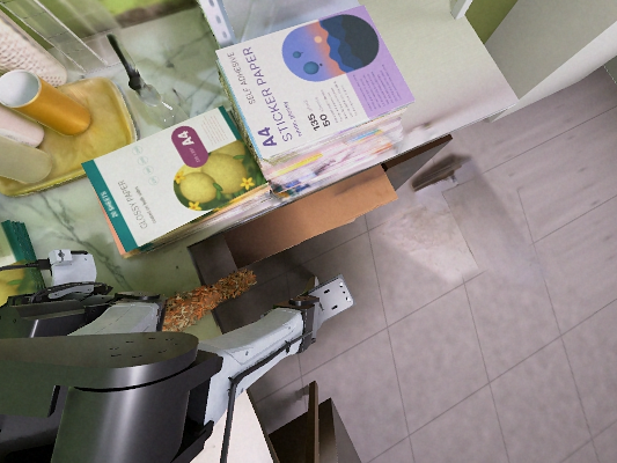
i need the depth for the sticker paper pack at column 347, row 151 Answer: 459 millimetres
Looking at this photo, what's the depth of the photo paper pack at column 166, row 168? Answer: 524 millimetres
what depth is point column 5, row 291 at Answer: 534 millimetres
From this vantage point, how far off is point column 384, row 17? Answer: 620 millimetres
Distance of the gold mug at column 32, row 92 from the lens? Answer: 558 millimetres
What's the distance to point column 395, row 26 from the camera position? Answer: 614 millimetres
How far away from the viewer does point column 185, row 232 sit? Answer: 522 millimetres
